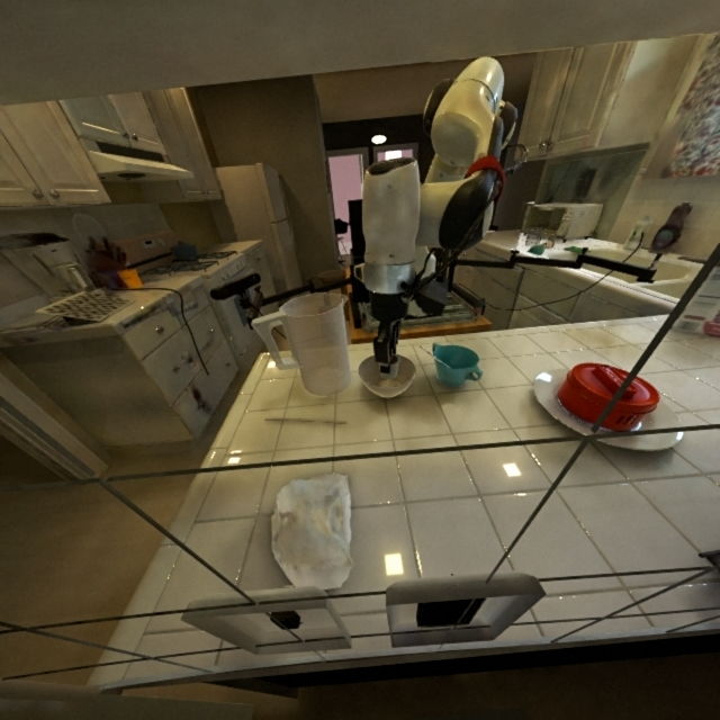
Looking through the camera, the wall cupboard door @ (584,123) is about one hundred thirty-three centimetres away.
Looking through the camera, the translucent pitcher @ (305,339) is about forty-eight centimetres away.
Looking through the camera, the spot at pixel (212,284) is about one hundred seventy-eight centimetres away.
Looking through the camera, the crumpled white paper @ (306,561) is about twenty-eight centimetres away.
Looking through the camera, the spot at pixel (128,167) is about one hundred forty centimetres away.
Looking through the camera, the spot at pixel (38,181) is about one hundred eleven centimetres away.
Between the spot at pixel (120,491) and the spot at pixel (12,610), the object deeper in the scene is the spot at pixel (120,491).
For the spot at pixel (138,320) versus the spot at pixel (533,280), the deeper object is the spot at pixel (533,280).
